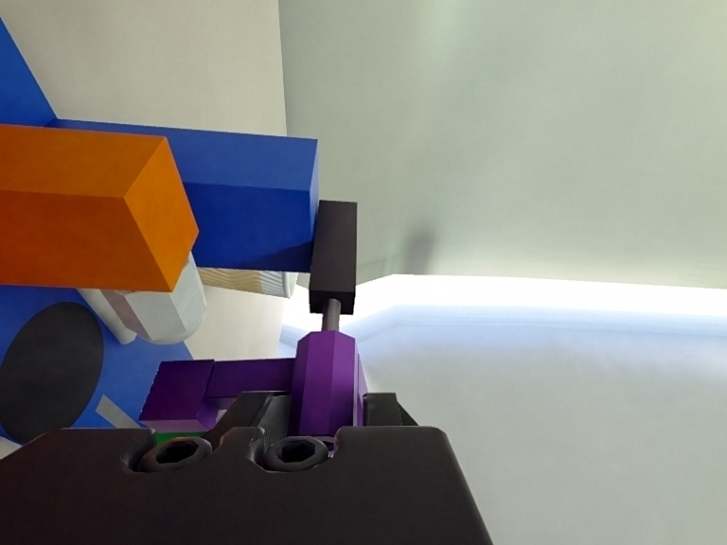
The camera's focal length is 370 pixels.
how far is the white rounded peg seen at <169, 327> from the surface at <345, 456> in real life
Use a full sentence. The white rounded peg seen at <169, 327> lies at a distance from the surface at <345, 456> of about 9.2 centimetres.
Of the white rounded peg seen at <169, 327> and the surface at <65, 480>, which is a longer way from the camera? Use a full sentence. Of the white rounded peg seen at <169, 327> and the surface at <65, 480>, the one farther from the camera is the white rounded peg seen at <169, 327>.
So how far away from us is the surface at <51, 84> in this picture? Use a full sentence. The surface at <51, 84> has a depth from the camera of 14.8 centimetres.
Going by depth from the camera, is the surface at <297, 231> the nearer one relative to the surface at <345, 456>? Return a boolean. false
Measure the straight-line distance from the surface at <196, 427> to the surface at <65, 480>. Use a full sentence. The straight-line distance between the surface at <196, 427> and the surface at <65, 480> is 10.2 centimetres.
